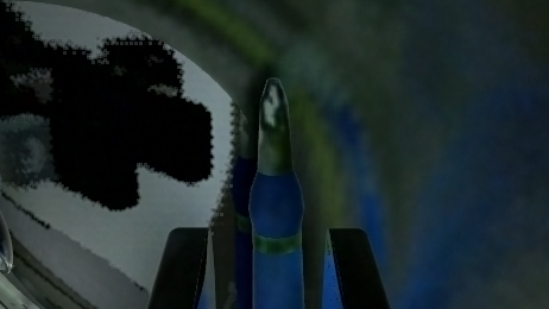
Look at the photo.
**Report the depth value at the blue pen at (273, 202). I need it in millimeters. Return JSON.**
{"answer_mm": 145}

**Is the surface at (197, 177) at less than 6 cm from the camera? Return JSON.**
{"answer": false}

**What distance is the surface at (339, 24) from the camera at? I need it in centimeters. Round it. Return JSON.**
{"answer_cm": 12}

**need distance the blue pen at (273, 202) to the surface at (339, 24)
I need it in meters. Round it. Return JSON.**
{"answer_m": 0.04}

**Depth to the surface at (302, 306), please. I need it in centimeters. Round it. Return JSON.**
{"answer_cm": 16}

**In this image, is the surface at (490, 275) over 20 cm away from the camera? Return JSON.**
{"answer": false}

